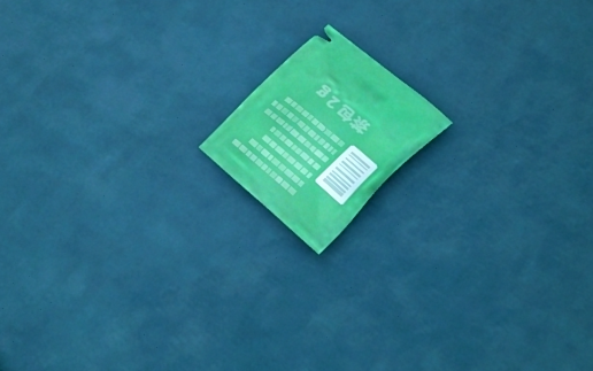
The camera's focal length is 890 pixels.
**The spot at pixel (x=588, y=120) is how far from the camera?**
Approx. 451 millimetres

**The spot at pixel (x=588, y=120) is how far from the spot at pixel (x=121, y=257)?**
Approx. 244 millimetres

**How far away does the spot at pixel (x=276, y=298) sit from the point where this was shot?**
Approx. 432 millimetres

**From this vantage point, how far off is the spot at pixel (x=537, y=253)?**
Approx. 431 millimetres

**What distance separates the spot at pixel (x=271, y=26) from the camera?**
Approx. 481 millimetres

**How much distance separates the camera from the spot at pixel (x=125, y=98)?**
Approx. 473 millimetres

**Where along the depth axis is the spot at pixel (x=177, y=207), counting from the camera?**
Approx. 451 millimetres

